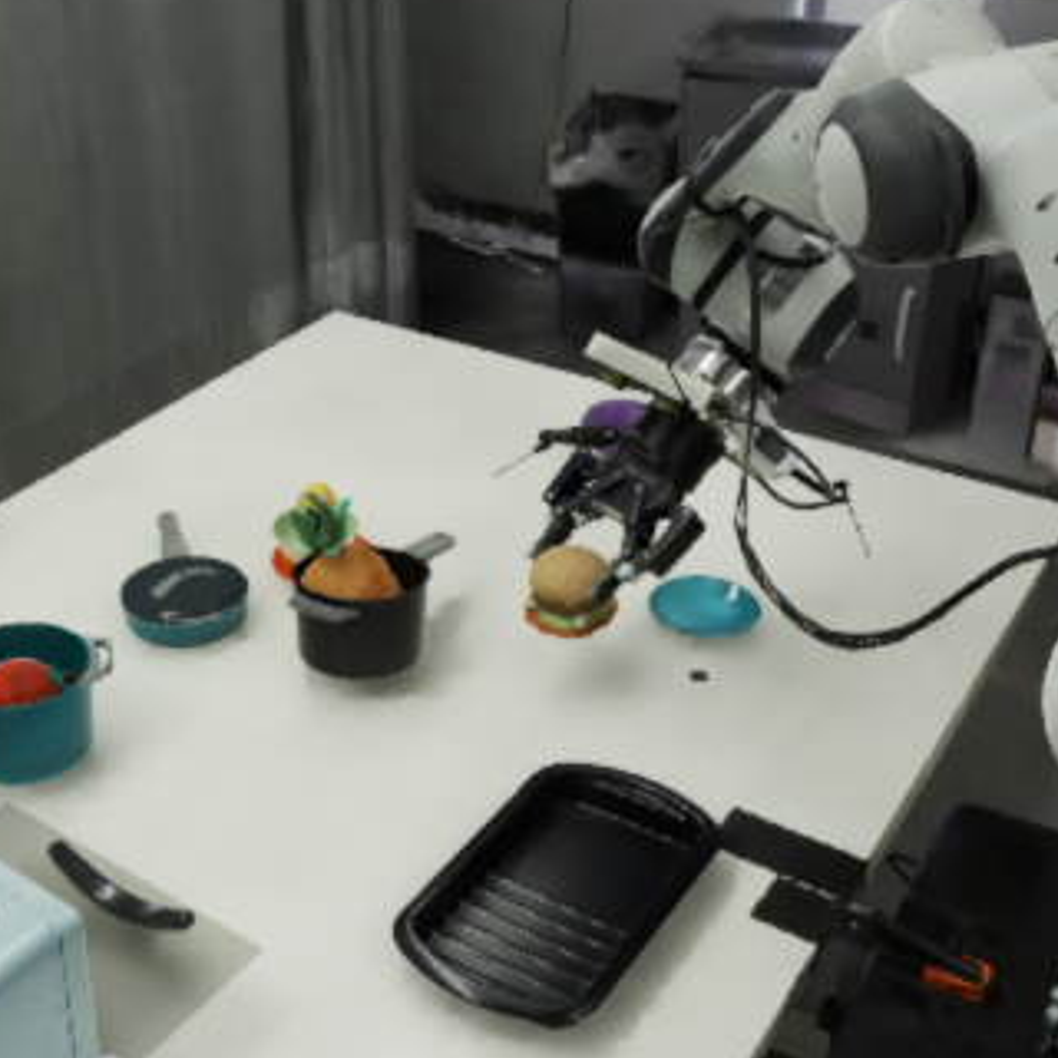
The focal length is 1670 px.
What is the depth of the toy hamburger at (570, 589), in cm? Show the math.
True size ≈ 7.5 cm
Opposite edges: (570, 545), (570, 637)
Size in pixels = 637 - 545 = 92 px
Distance from the camera = focal length * true size / size in pixels = 1670 * 7.5 / 92 = 136.1 cm
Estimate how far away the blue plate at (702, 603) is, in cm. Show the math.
True size ≈ 10.0 cm
Opposite edges: (648, 606), (760, 606)
Size in pixels = 760 - 648 = 112 px
Distance from the camera = focal length * true size / size in pixels = 1670 * 10.0 / 112 = 149.1 cm
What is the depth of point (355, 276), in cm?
319.6
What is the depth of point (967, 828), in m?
1.25
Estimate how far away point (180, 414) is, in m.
1.85
